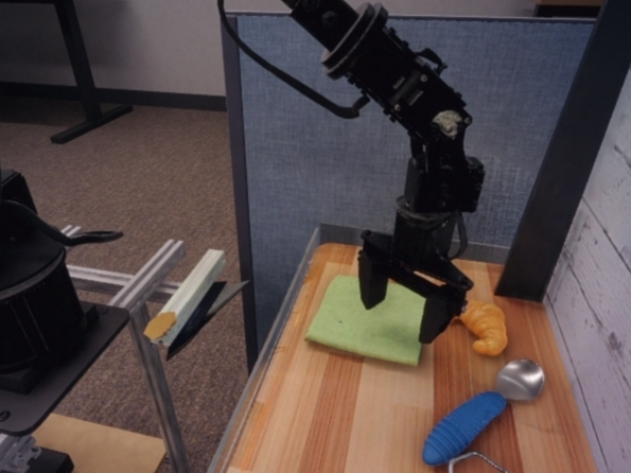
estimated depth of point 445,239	333 millimetres
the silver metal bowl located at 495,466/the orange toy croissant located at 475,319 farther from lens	the orange toy croissant
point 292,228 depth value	560 millimetres
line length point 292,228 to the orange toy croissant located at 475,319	262 millimetres
